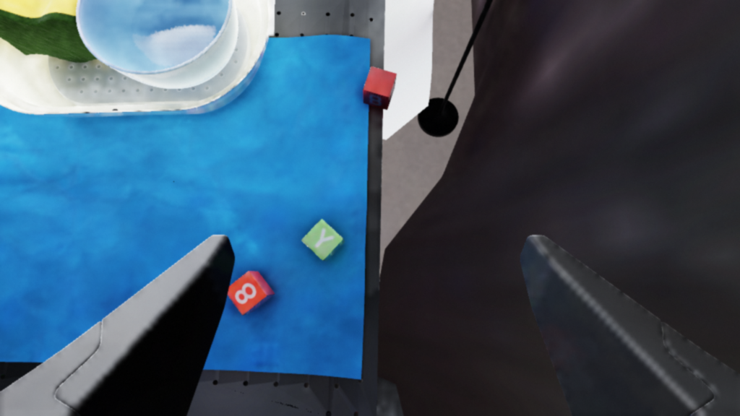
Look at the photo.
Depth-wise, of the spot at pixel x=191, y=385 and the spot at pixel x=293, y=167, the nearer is the spot at pixel x=191, y=385.
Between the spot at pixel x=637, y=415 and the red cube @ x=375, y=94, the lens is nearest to the spot at pixel x=637, y=415.
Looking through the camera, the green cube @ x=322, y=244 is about 0.334m away.
